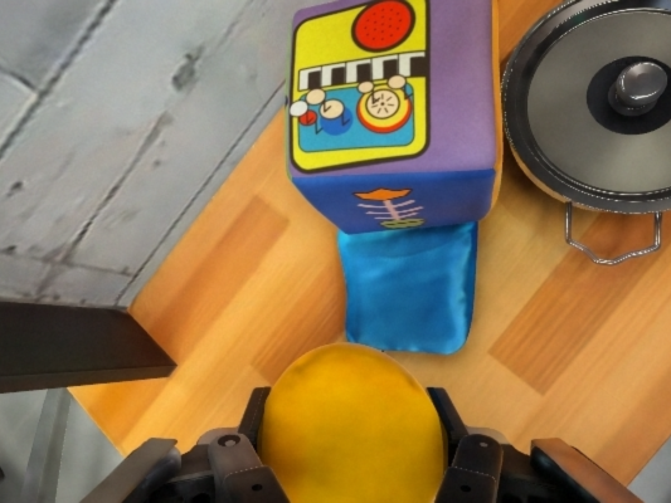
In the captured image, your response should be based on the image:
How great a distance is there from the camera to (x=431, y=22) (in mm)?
174

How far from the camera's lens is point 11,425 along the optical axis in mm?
1000

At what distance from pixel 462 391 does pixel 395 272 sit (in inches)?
2.57

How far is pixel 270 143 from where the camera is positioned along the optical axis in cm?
27.7

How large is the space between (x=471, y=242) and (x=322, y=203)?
0.079 metres

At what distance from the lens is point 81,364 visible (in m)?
0.211

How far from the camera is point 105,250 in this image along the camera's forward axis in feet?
0.790

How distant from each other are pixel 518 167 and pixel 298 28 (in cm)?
12.5

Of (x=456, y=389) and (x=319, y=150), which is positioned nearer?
(x=319, y=150)

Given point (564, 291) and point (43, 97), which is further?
point (564, 291)

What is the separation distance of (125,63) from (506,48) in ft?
0.608

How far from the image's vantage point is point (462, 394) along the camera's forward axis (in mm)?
227

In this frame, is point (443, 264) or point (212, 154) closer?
point (443, 264)

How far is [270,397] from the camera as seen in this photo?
0.160 meters

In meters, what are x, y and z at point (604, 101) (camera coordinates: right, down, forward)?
(0.111, -0.062, 0.196)

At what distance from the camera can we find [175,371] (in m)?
0.271

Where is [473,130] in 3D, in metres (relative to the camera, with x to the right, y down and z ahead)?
(0.048, -0.042, 0.166)
